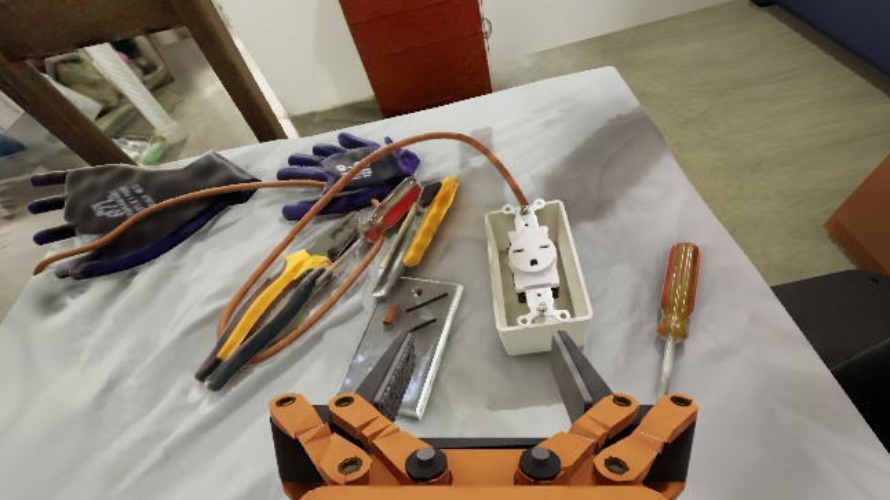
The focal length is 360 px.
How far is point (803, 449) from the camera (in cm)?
21.0
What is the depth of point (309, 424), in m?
0.107
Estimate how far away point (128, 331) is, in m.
0.347
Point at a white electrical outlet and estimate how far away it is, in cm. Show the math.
Pixel: (531, 276)
Opposite edges: (509, 267), (556, 260)
Size in pixels = √((556 - 509)² + (267 - 260)²) = 48 px
Actual size ≈ 3.2 cm
Depth = focal length · actual size / size in pixels = 360 · 3.2 / 48 = 24.0 cm
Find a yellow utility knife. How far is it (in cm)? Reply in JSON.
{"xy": [411, 251], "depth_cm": 32.2}
